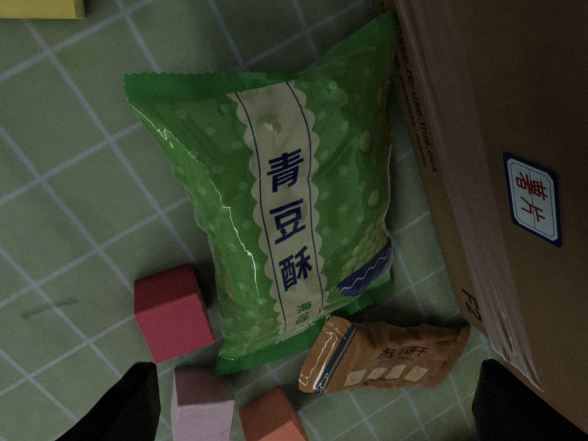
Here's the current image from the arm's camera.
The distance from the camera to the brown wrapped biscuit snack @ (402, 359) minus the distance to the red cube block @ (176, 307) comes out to 3.5 inches.
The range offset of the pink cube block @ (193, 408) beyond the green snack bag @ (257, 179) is 3.2 inches.
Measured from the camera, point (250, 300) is 8.7 inches away.
